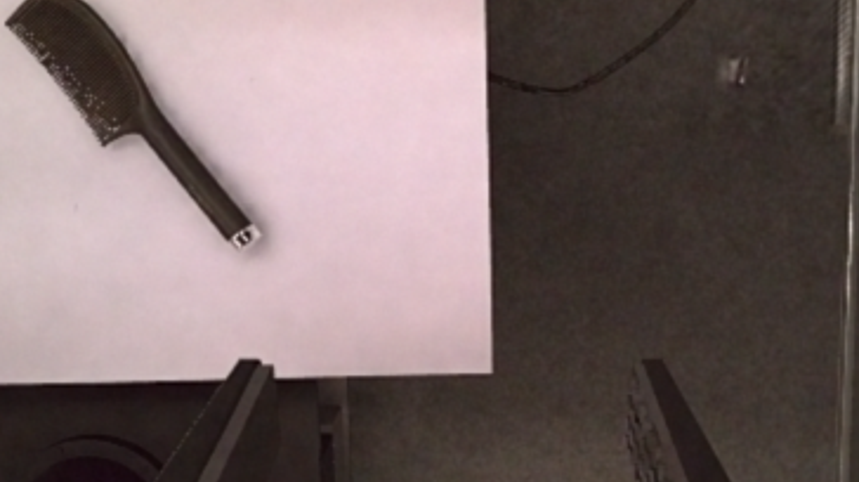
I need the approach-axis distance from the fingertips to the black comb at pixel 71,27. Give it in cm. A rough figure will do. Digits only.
31
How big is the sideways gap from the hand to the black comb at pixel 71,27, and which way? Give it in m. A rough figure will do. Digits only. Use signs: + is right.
-0.26
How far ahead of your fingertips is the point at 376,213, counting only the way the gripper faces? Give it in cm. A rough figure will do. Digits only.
29
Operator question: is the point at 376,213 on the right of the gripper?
no
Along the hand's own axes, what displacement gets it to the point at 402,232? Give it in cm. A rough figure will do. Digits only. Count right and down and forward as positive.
-4, 9, 29
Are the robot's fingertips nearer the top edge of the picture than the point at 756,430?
yes
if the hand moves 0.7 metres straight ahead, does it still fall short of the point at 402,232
no
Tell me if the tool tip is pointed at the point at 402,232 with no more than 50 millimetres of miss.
no
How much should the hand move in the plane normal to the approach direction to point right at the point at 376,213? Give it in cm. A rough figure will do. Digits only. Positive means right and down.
-6, 8
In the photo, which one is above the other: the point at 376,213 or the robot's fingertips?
the point at 376,213
